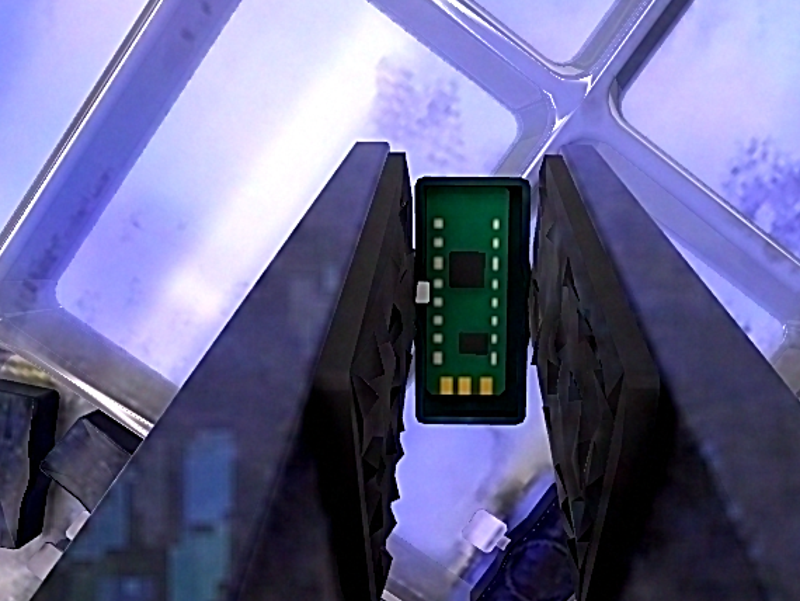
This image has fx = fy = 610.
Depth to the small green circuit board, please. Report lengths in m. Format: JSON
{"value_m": 0.083}
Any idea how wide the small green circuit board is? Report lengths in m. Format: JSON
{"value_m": 0.012}
